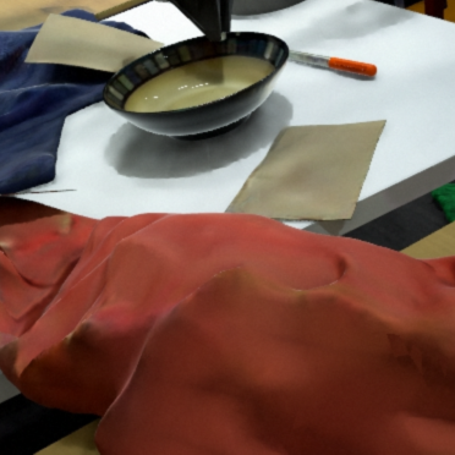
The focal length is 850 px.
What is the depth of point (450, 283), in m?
0.492
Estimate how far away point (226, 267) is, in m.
0.512
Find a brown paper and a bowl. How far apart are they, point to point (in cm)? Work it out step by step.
Brown paper: pixel (292, 174), depth: about 77.1 cm
Bowl: pixel (181, 87), depth: about 97.0 cm
Offset in the image plane: about 14.3 cm
Depth offset = 97.0 - 77.1 = 19.9 cm
Total distance = sqrt(offset in the image plane^2 + depth offset^2) = sqrt(14.3^2 + 19.9^2) = 24.5 cm
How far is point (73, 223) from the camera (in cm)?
77.3
